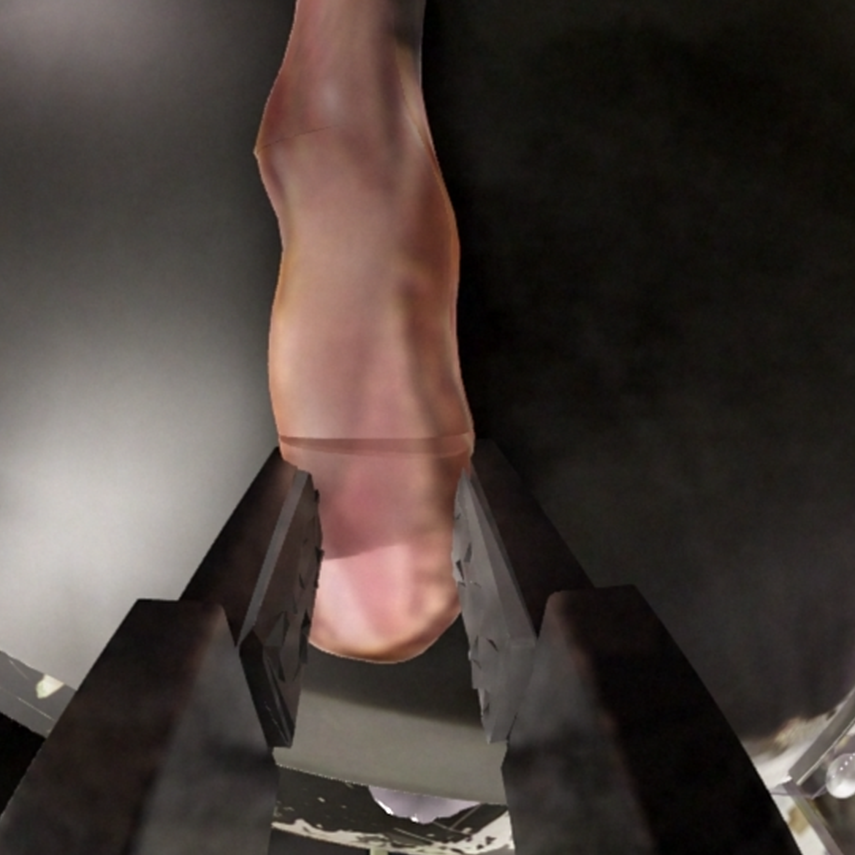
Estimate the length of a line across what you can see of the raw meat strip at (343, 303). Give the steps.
Physical span ≈ 2.4 cm
Endpoints: (272, 309), (457, 294)
Span in pixels = sqrt((457 - 272)^2 + (309 - 294)^2) = 186 px
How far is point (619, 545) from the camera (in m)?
0.092
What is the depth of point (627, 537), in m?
0.091
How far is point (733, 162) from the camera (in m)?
0.062
